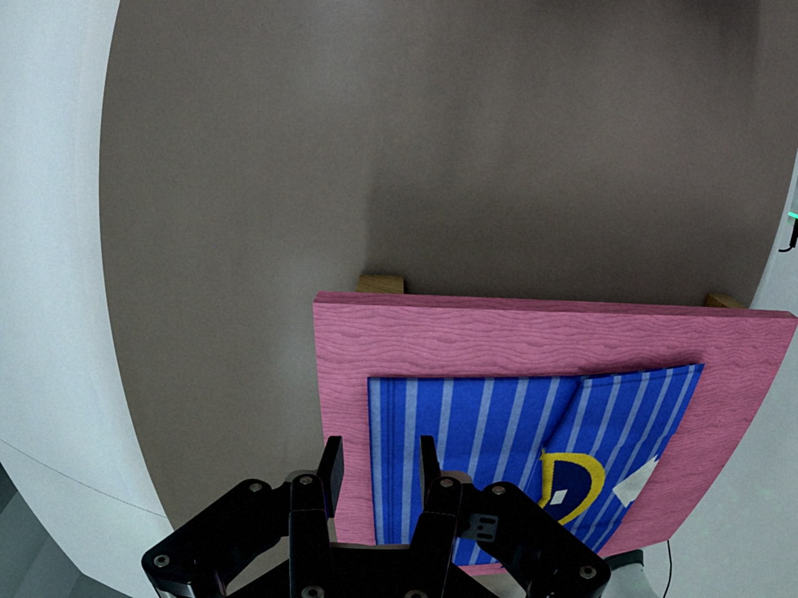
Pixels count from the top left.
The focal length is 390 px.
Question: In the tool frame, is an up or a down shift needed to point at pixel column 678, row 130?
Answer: To aim directly at pixel column 678, row 130, the end effector must shift, in its own frame, up.

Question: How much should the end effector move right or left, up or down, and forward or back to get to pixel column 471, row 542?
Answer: Move 87 mm to the right, 218 mm down and 148 mm forward.

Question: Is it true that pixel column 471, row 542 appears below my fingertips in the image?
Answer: Yes.

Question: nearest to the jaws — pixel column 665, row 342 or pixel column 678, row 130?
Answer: Go with pixel column 665, row 342.

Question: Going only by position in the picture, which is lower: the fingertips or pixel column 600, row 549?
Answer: In the picture, pixel column 600, row 549 appears lower than the fingertips.

